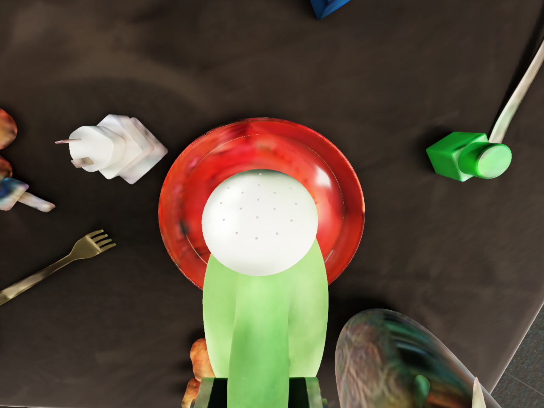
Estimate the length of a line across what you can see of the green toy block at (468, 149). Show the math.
Physical size ≈ 4.1 cm
Edge pixels: (468, 132), (468, 178)
Apparent size = 178 − 132 = 46 px
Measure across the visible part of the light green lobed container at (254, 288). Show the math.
Physical size ≈ 6.1 cm
Edge pixels: (203, 289), (328, 287)
Apparent size = √((328 − 203)² + (289 − 287)²) = 125 px
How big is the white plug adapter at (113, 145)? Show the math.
Physical size ≈ 6.2 cm
Edge pixels: (86, 170), (140, 121)
Apparent size = √((140 − 86)² + (170 − 121)²) = 73 px
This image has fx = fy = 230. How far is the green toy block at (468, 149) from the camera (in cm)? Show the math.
Distance = focal length × physical size ÷ apparent size = 230 × 4.1 ÷ 46 = 20.5 cm
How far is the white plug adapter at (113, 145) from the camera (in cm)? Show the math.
Distance = focal length × physical size ÷ apparent size = 230 × 6.2 ÷ 73 = 19.5 cm
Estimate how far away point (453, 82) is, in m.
0.210
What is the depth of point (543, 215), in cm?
25.7
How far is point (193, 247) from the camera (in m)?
0.254
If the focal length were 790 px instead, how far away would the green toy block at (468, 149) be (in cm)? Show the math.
Distance = focal length × physical size ÷ apparent size = 790 × 4.1 ÷ 46 = 70.4 cm
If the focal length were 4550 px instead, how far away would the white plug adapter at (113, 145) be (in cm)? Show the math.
Distance = focal length × physical size ÷ apparent size = 4550 × 6.2 ÷ 73 = 386.4 cm
